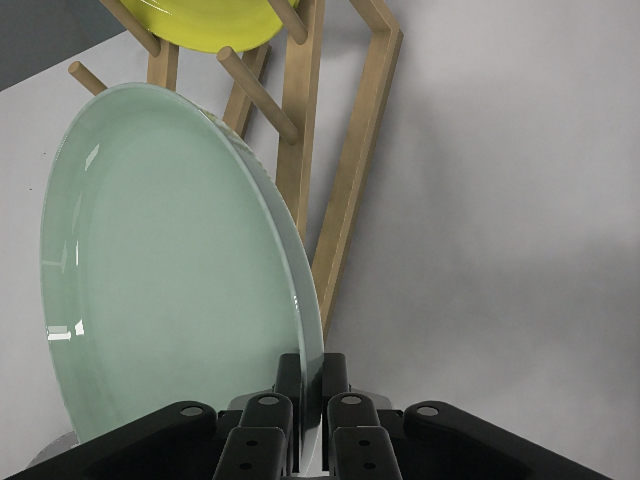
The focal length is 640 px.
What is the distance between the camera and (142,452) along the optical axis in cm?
13.7

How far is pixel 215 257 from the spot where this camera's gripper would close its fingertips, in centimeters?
6.0

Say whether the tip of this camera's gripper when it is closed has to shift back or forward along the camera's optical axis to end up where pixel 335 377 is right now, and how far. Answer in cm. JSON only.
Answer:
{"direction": "back", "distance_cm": 2.5}

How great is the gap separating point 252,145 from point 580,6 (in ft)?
0.808

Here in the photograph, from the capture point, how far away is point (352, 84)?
0.462 metres

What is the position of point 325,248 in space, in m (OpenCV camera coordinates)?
(0.004, 0.005, 0.405)

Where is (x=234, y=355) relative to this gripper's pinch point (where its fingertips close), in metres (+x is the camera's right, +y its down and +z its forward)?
(-0.029, -0.004, 0.025)

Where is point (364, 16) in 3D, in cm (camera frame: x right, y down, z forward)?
(3.0, -15.0, 42.6)

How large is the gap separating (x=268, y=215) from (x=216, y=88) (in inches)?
14.97

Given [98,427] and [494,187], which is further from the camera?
[494,187]

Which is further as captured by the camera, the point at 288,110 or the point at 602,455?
the point at 288,110

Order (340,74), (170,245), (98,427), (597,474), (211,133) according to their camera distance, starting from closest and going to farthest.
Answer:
(597,474) < (211,133) < (170,245) < (98,427) < (340,74)

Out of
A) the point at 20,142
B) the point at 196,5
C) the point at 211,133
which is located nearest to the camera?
the point at 211,133

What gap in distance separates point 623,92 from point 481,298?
5.56 inches

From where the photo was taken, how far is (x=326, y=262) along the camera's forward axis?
0.401 metres

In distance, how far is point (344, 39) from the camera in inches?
18.92

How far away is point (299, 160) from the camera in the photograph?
36.0 centimetres

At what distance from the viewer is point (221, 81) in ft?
1.760

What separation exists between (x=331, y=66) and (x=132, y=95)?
0.266 m

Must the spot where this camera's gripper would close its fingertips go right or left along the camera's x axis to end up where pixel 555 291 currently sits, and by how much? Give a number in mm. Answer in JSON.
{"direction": "right", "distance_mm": 129}

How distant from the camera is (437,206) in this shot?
0.395m

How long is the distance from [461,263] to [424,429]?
23.8 centimetres

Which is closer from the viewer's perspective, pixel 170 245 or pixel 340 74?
pixel 170 245

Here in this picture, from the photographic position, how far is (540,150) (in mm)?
373

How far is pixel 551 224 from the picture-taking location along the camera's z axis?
1.167ft

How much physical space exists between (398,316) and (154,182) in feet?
0.612

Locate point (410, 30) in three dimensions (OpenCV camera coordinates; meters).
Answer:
(0.064, -0.149, 0.451)
